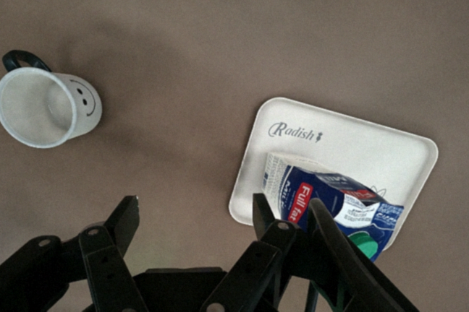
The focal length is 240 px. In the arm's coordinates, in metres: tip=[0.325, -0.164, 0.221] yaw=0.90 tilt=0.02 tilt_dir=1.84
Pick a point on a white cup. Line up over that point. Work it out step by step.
White cup: pixel (33, 101)
Spot straight below the gripper: (205, 138)
Error right in the image ≈ -0.239 m
Error up in the image ≈ 0.070 m
Image right, in the arm's axes = (cos(yaw), sin(yaw)) = (cos(0.90), sin(0.90)) = (0.622, 0.783)
Image up, in the arm's axes = (-sin(yaw), cos(yaw)) = (-0.783, 0.622)
Move = error right × image right + error up × image up = -0.239 × (0.622, 0.783) + 0.070 × (-0.783, 0.622) = (-0.203, -0.144) m
Goal = tip + move = (0.325, -0.164) + (-0.203, -0.144) = (0.122, -0.308) m
Length of the move = √((-0.203)² + (-0.144)²) = 0.249 m
Lined up before moving (within 0.02 m)? 0.249 ≥ 0.02, so no
